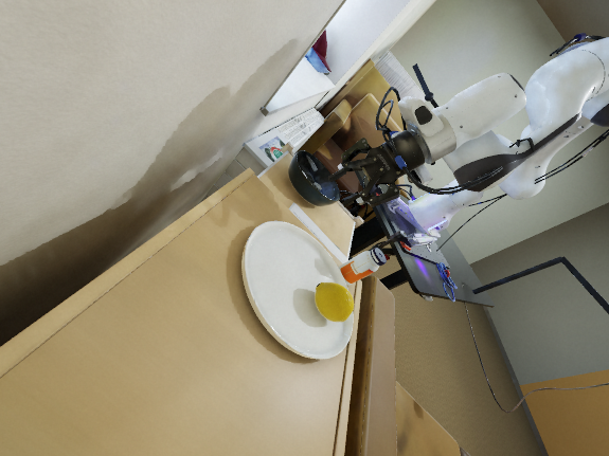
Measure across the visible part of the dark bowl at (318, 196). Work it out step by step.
Physical size ≈ 17.2 cm
Edge pixels: (291, 159), (334, 202)
Size in the image = √((334 - 291)² + (202 - 159)²) = 61 px
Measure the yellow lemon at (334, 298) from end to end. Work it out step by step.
Physical size ≈ 6.5 cm
Edge pixels: (334, 282), (334, 321)
Size in the image = 321 - 282 = 39 px
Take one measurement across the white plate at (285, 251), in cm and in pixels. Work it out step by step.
Physical size ≈ 26.0 cm
Edge pixels: (263, 223), (330, 357)
Size in the image = √((330 - 263)² + (357 - 223)²) = 150 px
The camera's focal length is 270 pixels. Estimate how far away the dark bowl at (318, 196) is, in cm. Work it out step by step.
Distance from the camera = focal length · physical size / size in the image = 270 · 17.2 / 61 = 76.1 cm
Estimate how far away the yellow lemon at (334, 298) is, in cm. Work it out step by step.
Distance from the camera = focal length · physical size / size in the image = 270 · 6.5 / 39 = 45.0 cm
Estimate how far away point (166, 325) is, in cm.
31.0
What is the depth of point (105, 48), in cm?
21.2
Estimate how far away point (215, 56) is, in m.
0.349
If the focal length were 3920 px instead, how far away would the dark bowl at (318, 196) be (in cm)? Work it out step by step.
Distance from the camera = focal length · physical size / size in the image = 3920 · 17.2 / 61 = 1105.3 cm
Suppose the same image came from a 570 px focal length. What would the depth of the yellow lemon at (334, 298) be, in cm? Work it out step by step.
Distance from the camera = focal length · physical size / size in the image = 570 · 6.5 / 39 = 95.0 cm
